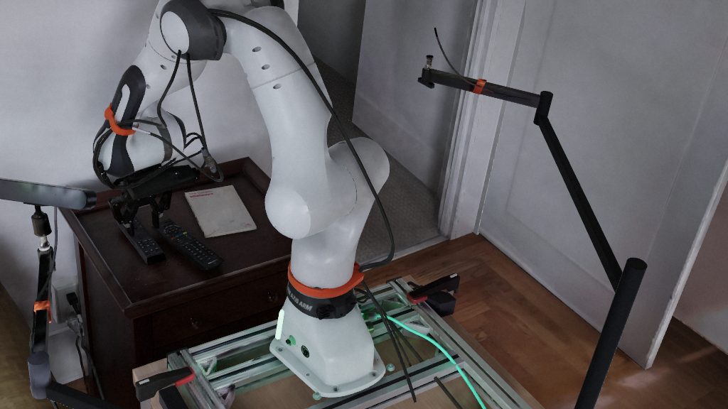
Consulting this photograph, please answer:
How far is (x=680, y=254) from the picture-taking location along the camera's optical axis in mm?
2439

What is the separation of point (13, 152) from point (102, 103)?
230mm

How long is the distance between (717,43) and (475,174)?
1.048m

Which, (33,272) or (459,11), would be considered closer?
(33,272)

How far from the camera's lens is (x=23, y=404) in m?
1.396

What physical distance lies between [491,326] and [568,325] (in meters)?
0.270

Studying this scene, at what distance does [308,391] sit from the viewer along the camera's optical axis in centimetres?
149.7

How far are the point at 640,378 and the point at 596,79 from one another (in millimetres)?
954

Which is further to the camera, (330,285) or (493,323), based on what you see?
(493,323)

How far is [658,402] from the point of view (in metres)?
2.560

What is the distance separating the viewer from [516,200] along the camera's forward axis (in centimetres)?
298.0

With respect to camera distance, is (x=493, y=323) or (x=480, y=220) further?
(x=480, y=220)

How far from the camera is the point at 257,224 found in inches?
78.74

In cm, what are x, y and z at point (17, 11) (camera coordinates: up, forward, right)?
(41.1, 176.9, -73.6)

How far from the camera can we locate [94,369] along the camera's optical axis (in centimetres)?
216.2

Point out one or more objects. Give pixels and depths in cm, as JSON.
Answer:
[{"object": "white book", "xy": [231, 217], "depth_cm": 199.7}, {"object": "black remote", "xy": [188, 241], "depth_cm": 187.5}]

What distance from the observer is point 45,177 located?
2014 mm

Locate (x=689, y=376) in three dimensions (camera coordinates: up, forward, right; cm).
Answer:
(-55.3, 267.2, 104.3)
